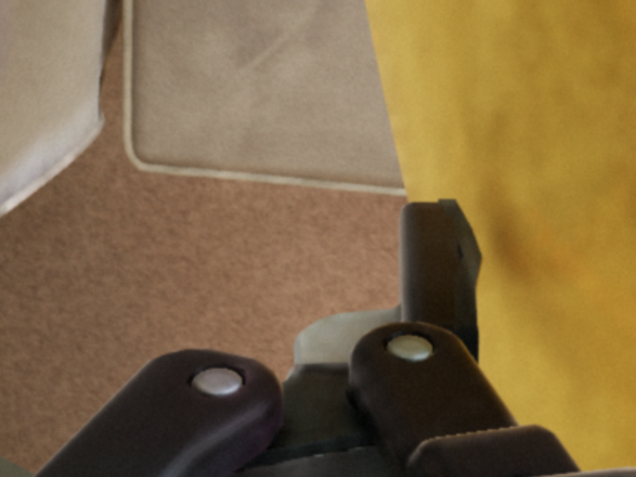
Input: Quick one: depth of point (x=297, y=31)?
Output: 759 mm
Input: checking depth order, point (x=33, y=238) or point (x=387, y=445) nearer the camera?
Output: Point (x=387, y=445)
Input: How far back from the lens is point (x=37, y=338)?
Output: 1395 mm
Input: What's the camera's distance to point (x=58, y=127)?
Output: 716 mm
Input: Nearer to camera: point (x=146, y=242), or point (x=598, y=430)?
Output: Point (x=598, y=430)
